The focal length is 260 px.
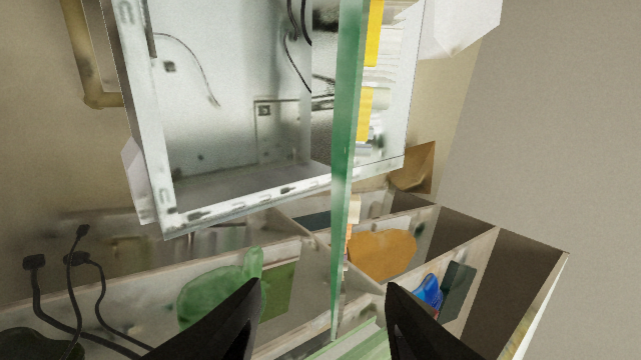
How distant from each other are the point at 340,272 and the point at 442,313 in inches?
35.53

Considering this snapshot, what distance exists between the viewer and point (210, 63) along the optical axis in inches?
12.21

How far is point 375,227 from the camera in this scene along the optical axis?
3.045 ft

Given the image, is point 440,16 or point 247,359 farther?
point 440,16

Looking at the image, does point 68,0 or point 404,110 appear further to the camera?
point 404,110

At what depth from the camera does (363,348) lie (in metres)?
0.45

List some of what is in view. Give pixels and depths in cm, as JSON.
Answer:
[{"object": "thick black cable", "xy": [34, 262], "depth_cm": 45.3}, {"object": "green motherboard", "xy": [361, 30], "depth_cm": 5.8}]

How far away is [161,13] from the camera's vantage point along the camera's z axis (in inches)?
10.54

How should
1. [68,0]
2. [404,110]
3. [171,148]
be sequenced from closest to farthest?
1. [68,0]
2. [171,148]
3. [404,110]

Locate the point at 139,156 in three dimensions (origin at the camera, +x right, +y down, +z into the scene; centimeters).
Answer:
(-15.2, -2.0, 21.6)

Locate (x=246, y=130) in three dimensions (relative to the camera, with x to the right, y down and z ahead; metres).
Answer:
(-0.104, -0.070, 0.364)

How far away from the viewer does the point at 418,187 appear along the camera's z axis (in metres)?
1.39

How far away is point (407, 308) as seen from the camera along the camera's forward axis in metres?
0.08

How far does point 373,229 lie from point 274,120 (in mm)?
664

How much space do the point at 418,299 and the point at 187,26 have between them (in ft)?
2.08

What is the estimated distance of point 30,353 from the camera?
0.38 meters

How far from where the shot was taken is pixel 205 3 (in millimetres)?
289

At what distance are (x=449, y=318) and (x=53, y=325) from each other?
102.2 cm
